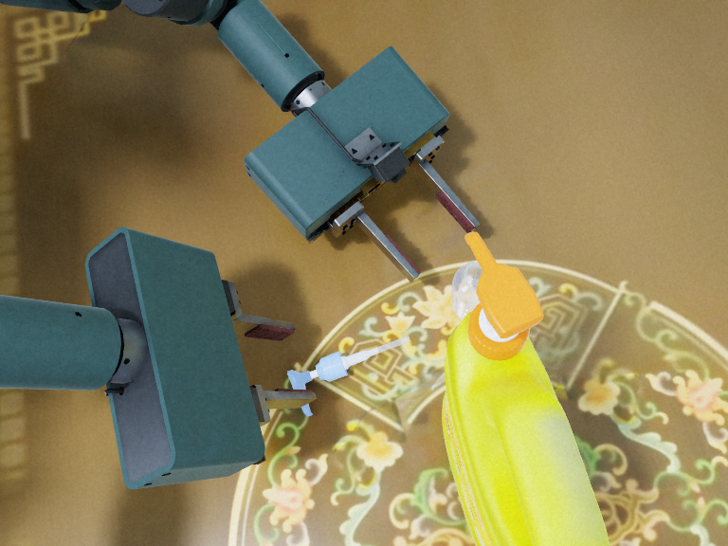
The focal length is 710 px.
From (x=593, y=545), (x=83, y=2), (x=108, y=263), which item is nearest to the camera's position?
(x=593, y=545)

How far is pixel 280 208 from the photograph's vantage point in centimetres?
56.9

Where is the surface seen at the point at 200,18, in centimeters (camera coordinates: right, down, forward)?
(-12.8, -19.9, 55.7)

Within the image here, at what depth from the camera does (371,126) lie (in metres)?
0.559

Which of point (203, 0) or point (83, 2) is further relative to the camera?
point (83, 2)

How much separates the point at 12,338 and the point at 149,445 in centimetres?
9.8

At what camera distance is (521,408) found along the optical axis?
33.8 cm

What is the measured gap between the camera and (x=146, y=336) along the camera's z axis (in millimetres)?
412

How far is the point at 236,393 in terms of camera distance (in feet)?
1.457

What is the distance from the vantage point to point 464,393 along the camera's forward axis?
0.389m

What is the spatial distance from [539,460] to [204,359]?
21.2 centimetres

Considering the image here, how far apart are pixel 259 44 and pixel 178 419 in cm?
31.2

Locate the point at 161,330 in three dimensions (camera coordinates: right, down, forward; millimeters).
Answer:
(-119, 34, 419)

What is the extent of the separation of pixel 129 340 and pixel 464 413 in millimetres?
192

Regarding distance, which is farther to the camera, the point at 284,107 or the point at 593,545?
the point at 284,107

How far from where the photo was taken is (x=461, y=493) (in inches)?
19.84

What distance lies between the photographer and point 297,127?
553 millimetres
